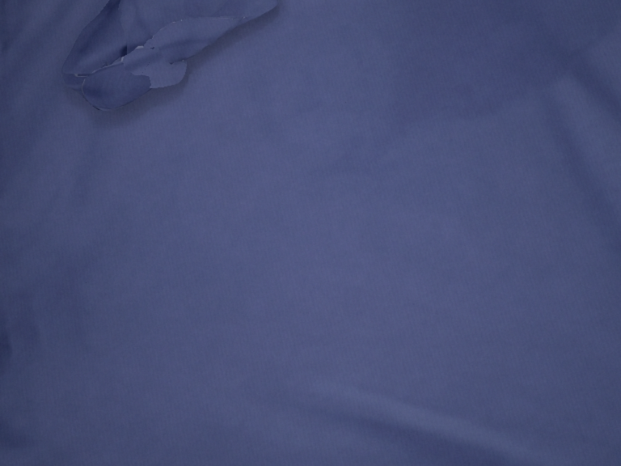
depth of the spot at pixel [237, 193]
(in millimetres) Answer in a sentence.
=> The depth of the spot at pixel [237, 193] is 1059 millimetres.
depth of the spot at pixel [126, 349]
(in millimetres) Answer in a sentence.
=> The depth of the spot at pixel [126, 349] is 1025 millimetres.
depth of the spot at pixel [539, 120]
(in millimetres) Answer in a sentence.
=> The depth of the spot at pixel [539, 120] is 1039 millimetres.
depth of the spot at pixel [236, 240]
(in millimetres) Answer in a sentence.
=> The depth of the spot at pixel [236, 240] is 1043 millimetres.
depth of the spot at pixel [199, 93]
(in millimetres) Answer in a sentence.
=> The depth of the spot at pixel [199, 93] is 1101 millimetres.
depth of the spot at pixel [230, 193]
(in millimetres) Answer in a sentence.
=> The depth of the spot at pixel [230, 193] is 1060 millimetres.
Find the depth of the spot at pixel [354, 67]. (in millimetres) Answer in a sentence.
=> In this image, the depth of the spot at pixel [354, 67] is roughly 1084 millimetres.
Not the pixel distance, the real one: how far is the spot at pixel [126, 349] from the spot at pixel [237, 193] (millimetres)? Answer in a sentence.
=> The 3D distance between the spot at pixel [126, 349] and the spot at pixel [237, 193] comes to 93 millimetres.
